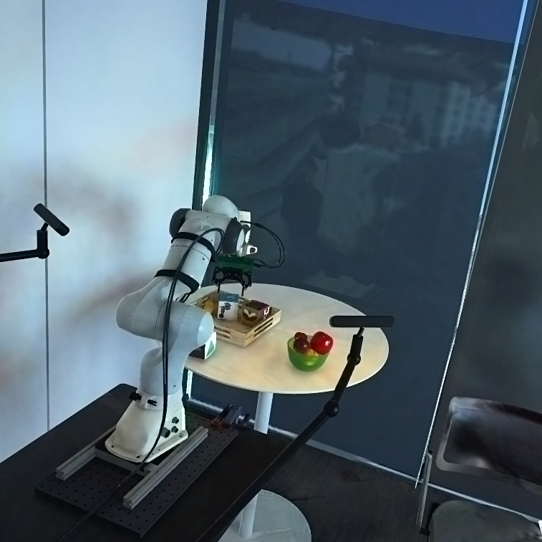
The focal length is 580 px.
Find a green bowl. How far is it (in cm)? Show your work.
Position in the image: (295, 359)
Edges: (287, 349), (323, 364)
Span in the image = sqrt((323 - 287)^2 + (364 - 349)^2) = 39 px
True span ≈ 13.3 cm
Distance from the camera = focal length * true span / span in the image = 580 * 13.3 / 39 = 197.8 cm
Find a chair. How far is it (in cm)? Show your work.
Position in the image: (495, 441)
Edges: (498, 480), (518, 406)
Span in the image = sqrt((518 - 498)^2 + (480 - 406)^2) = 77 px
True span ≈ 28.1 cm
Distance from the camera = focal length * true span / span in the image = 580 * 28.1 / 77 = 211.7 cm
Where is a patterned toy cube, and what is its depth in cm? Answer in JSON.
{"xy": [227, 311], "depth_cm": 225.4}
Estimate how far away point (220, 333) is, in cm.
215.4
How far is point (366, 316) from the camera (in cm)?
151.7
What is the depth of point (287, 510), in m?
2.825
